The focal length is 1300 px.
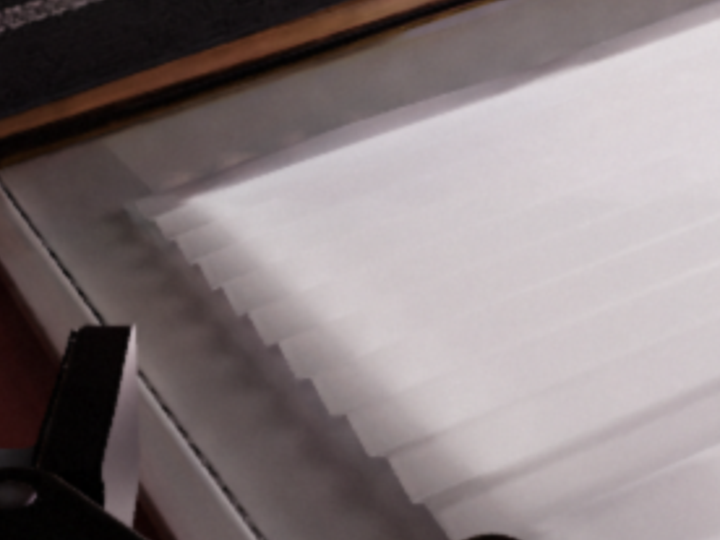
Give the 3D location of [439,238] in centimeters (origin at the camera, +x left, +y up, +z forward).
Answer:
(-5.8, 2.2, 96.9)

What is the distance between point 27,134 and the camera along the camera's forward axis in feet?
4.256

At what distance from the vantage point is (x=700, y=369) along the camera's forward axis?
78.2cm

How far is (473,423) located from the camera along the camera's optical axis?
0.744 metres

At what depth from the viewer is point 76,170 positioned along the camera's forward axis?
4.107 ft

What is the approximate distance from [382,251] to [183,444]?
26.2 centimetres

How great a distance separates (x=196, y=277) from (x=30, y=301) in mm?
130

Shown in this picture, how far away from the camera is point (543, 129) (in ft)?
3.734

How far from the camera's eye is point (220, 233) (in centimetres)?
103.3

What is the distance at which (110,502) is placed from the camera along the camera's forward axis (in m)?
0.128

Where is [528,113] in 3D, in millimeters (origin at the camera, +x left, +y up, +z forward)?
(-144, 134, 1150)

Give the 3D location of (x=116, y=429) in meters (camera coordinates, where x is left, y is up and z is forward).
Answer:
(0.025, -0.016, 0.133)

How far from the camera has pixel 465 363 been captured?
815mm

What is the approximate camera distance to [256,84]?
4.529 feet
